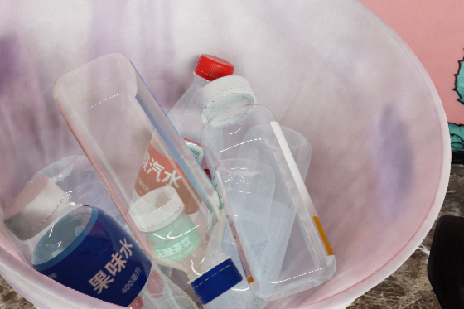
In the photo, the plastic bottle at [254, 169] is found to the right of the gripper.
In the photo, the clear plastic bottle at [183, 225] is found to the left of the gripper.
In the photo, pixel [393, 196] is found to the right of the gripper.
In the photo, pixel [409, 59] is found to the right of the gripper.
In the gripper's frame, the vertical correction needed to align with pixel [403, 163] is 0.029 meters down.
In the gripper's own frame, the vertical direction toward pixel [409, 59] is up.
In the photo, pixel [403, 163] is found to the right of the gripper.
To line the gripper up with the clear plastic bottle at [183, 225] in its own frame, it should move 0.011 meters to the left and 0.069 meters down.
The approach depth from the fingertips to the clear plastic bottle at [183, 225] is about 0.158 meters.
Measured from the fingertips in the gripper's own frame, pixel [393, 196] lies 0.105 meters to the right, 0.045 meters down and 0.144 meters forward.
